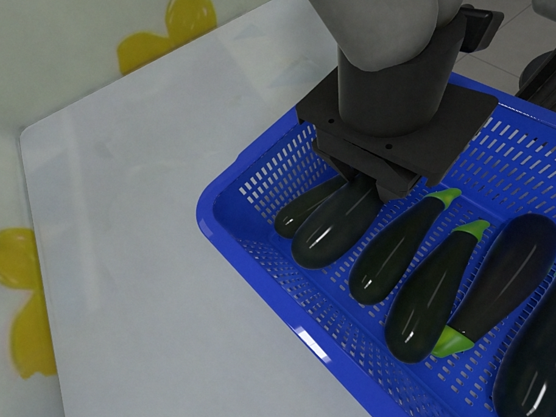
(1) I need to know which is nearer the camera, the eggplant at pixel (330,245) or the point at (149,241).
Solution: eggplant at pixel (330,245)
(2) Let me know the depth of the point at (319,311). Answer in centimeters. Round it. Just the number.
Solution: 22
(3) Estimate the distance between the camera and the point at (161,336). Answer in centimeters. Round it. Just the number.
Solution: 30
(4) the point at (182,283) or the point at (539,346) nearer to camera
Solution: point at (539,346)
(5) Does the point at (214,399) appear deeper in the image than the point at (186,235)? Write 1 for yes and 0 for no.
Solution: 0
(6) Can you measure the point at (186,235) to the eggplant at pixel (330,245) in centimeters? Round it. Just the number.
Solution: 21
